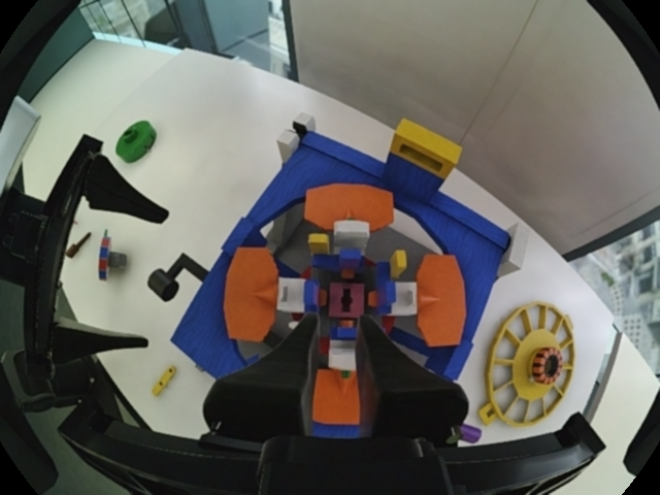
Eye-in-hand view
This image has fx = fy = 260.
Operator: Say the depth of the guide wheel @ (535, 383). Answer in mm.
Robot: 306
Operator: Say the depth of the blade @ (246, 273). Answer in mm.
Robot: 206
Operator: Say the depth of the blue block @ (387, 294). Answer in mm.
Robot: 166
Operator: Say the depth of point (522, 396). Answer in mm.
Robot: 306
